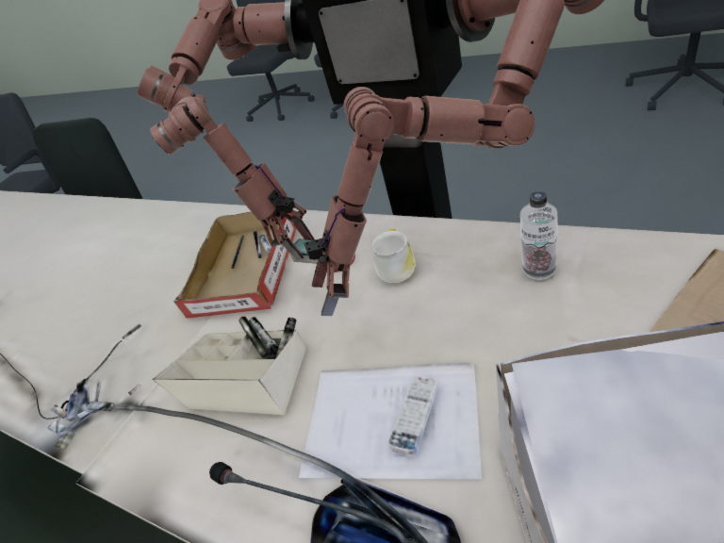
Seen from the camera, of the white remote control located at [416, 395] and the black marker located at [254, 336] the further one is the black marker.
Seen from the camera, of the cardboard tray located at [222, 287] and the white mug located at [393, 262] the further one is the cardboard tray.
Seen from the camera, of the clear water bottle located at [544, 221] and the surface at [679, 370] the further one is the clear water bottle located at [544, 221].
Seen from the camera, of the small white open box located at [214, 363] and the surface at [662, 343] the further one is the small white open box located at [214, 363].
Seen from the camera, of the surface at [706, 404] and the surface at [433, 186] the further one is the surface at [433, 186].
